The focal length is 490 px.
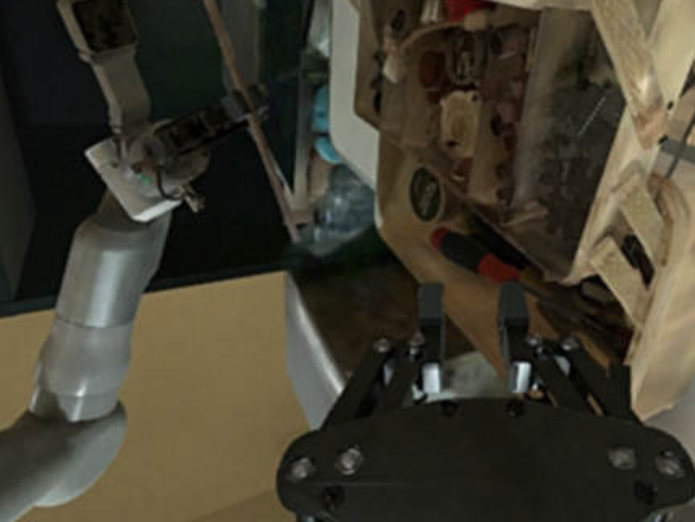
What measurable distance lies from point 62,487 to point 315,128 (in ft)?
2.114

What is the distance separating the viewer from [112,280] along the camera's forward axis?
592mm

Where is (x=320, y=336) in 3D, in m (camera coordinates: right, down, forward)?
(-0.038, 0.143, 0.994)

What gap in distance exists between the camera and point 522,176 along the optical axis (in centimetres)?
25.5

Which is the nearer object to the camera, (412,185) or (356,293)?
(412,185)

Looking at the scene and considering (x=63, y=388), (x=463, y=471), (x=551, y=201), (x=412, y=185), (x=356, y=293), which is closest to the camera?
(x=463, y=471)

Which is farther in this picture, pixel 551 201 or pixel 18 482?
pixel 18 482

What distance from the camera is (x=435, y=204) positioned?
1.560 feet

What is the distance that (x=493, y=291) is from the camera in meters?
0.435

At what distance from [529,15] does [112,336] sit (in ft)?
1.819

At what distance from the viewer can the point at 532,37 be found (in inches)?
9.36

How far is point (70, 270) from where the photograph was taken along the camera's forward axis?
59.4 centimetres

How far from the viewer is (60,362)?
61.5 cm

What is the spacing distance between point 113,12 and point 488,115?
343mm

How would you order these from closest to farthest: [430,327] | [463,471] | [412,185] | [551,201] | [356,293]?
[463,471] → [430,327] → [551,201] → [412,185] → [356,293]

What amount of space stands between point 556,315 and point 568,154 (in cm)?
17.0

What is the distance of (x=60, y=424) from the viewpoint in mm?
633

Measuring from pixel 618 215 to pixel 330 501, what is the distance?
182mm

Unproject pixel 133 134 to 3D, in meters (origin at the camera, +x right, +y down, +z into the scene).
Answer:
(-0.196, -0.123, 0.519)

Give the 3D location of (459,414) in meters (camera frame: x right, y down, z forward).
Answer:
(0.028, 0.036, 0.118)

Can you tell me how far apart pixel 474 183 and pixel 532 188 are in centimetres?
4.1

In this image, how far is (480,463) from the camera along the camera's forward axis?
107 mm

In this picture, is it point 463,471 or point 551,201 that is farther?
point 551,201
